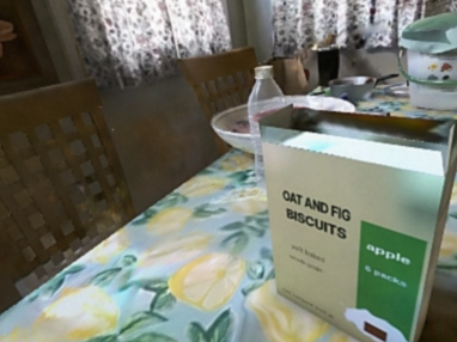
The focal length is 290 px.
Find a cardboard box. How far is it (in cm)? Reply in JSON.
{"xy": [383, 199], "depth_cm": 18.7}
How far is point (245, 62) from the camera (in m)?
1.184
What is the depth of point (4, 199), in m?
0.665
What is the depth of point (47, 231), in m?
0.757
